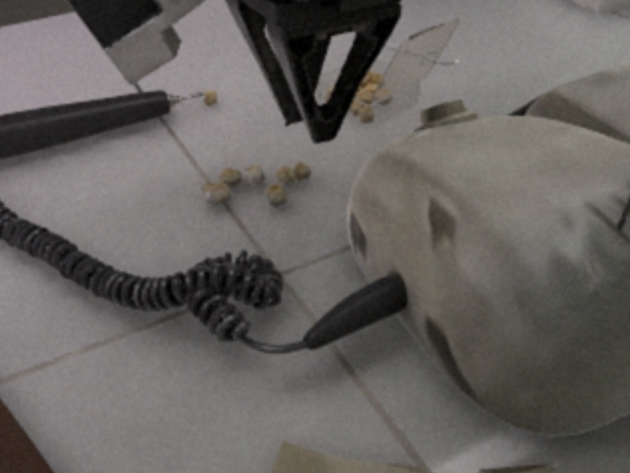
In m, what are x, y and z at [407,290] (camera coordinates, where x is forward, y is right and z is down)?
(0.269, 0.039, 0.023)

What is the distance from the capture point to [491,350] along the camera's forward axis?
23.1 cm

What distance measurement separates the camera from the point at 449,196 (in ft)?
0.800

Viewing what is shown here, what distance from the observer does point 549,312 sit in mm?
215

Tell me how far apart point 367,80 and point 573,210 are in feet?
0.840

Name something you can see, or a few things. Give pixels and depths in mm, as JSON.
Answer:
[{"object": "cream micromotor control box", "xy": [479, 240], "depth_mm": 231}]

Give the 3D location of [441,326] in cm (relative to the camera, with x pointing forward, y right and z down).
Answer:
(25.0, 4.9, 3.6)

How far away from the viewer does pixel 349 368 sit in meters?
0.274

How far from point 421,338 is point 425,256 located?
3.8cm

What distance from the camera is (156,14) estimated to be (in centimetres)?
26.5

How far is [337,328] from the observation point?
258 millimetres

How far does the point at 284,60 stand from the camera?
29.8cm

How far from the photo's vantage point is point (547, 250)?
0.216 meters
